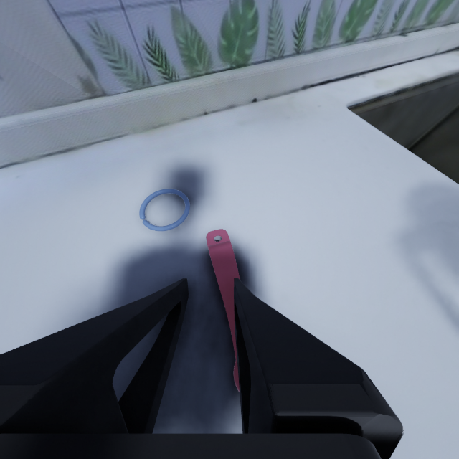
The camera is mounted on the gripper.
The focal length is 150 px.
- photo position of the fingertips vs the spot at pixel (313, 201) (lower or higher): lower
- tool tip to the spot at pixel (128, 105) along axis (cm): 11.1
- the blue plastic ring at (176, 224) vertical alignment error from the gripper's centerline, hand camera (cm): 3.3 up
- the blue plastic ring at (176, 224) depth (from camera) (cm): 12.8
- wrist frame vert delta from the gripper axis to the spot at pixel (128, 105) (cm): 14.9 up
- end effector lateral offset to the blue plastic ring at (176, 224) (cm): 3.3 to the left
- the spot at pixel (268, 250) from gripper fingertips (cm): 5.3
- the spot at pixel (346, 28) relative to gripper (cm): 17.5 to the right, then 27.3 up, then 19.2 forward
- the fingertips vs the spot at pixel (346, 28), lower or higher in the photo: lower
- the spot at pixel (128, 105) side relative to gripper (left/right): left
